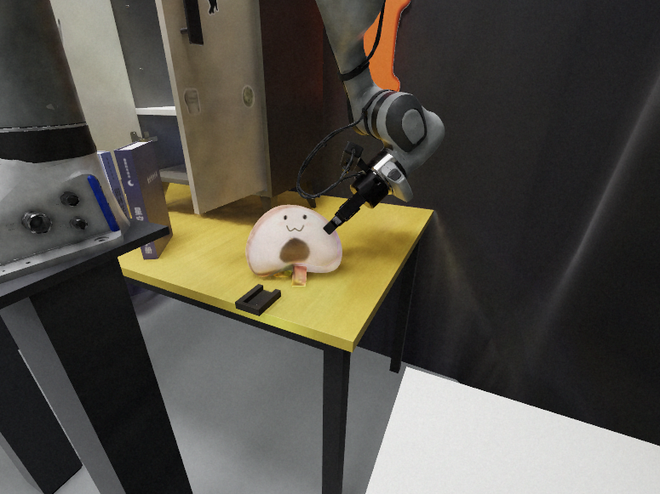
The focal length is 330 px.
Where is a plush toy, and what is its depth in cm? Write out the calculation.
Location: (286, 226)
Edge pixels: (250, 232), (341, 259)
Apparent size = sqrt((341 - 250)**2 + (259 - 232)**2) = 95 px
True size ~ 21.2 cm
Distance from the camera = focal length * true size / apparent size = 330 * 21.2 / 95 = 73.6 cm
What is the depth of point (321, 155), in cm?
112.4
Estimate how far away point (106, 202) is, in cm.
42.0
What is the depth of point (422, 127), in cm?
66.6
